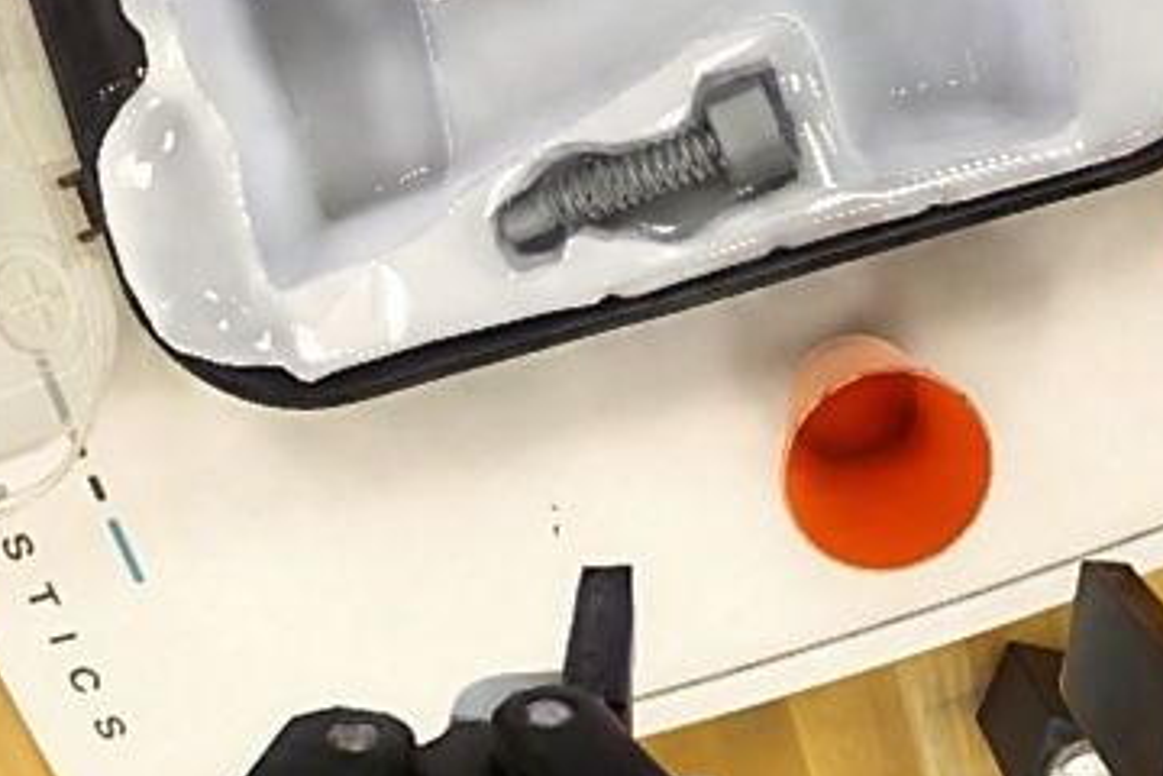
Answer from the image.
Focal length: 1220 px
camera proximity the grey toy bolt at column 747, row 153 vs the orange cup at column 906, row 502 = The grey toy bolt
the orange cup at column 906, row 502 grasp width = 4 cm
d(the orange cup at column 906, row 502, the grey toy bolt at column 747, row 153) = 9 cm
